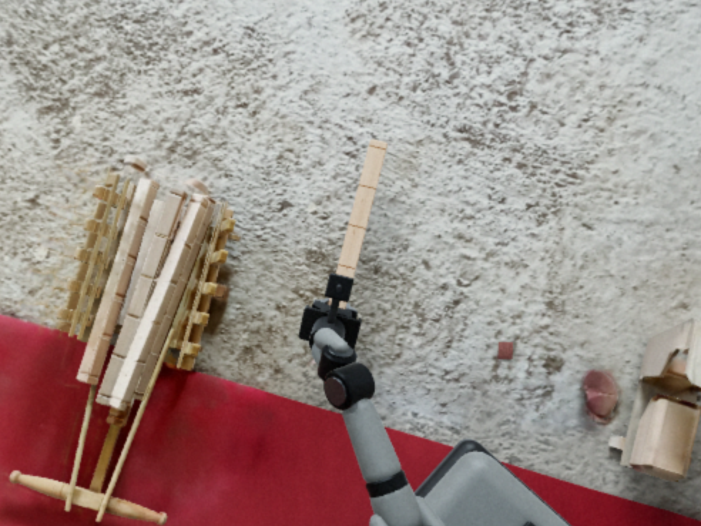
From the camera, how far is the point at column 688, row 387? Measure in metres.
1.42
depth from camera for the segmented wooden slat at column 355, row 227
Measure in metres.
1.41
Can you tell if the point at column 44, row 485 is more than 1.7 meters away from the camera?
no
What's the camera depth reading for the point at column 84, row 391? Measure in metres.
1.44
I want to know how far the point at column 208, row 307 is from the camera. Measure in metres.
1.43
How far is the point at column 59, row 469 from where the picture was taken? Measure in metres.
1.41
what's the real distance the point at column 688, row 387 to the segmented wooden slat at column 355, row 227
Measure in metres.
0.68
